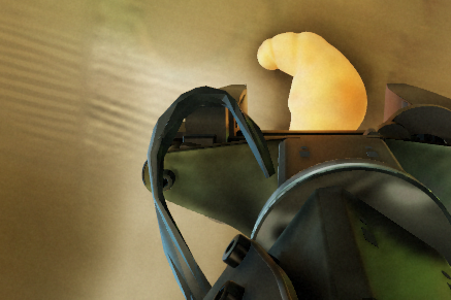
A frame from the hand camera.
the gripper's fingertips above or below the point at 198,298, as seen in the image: Above
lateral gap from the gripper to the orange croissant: Left by 0.1 cm
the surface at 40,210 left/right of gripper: Left
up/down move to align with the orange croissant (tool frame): Up by 0.2 cm
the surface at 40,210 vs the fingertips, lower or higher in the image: Lower
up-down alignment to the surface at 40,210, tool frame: Down by 5.7 cm
